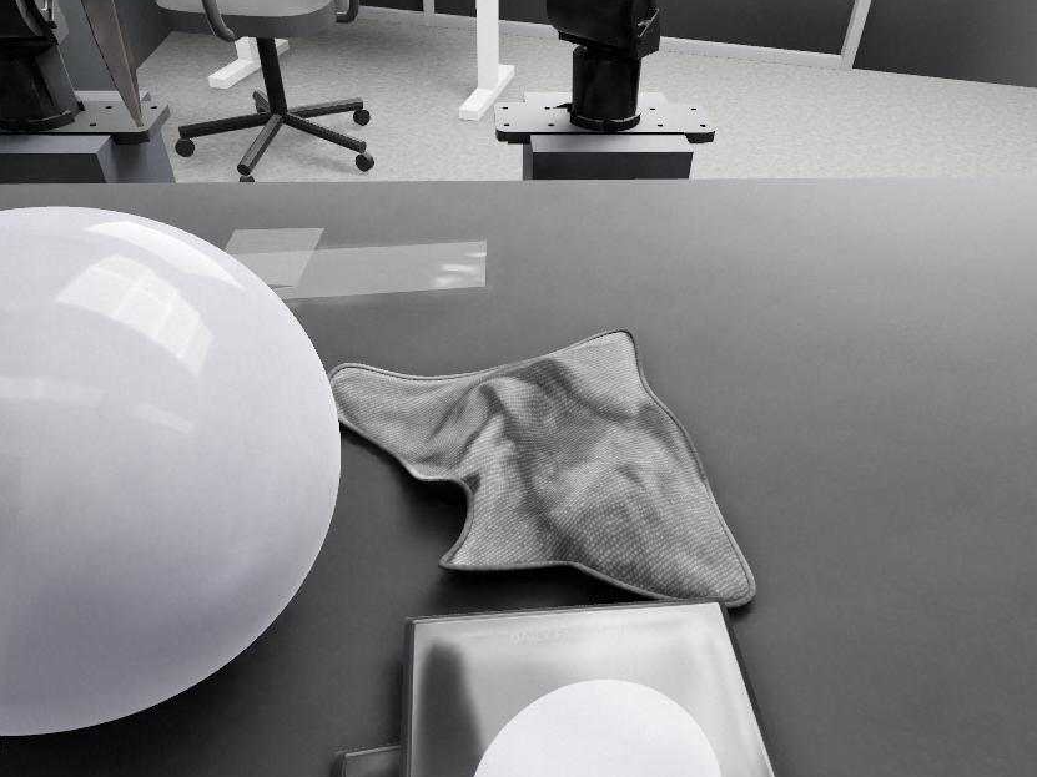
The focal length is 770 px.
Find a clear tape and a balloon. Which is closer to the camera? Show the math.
Clear tape: pixel (432, 262), depth ≈ 51.6 cm
Balloon: pixel (175, 376), depth ≈ 21.1 cm
Depths: 21.1 < 51.6
Closer to the camera: balloon
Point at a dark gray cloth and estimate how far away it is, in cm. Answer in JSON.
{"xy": [558, 437], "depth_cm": 38.3}
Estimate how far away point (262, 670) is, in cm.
29.5
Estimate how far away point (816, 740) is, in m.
0.280
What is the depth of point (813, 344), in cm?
46.1
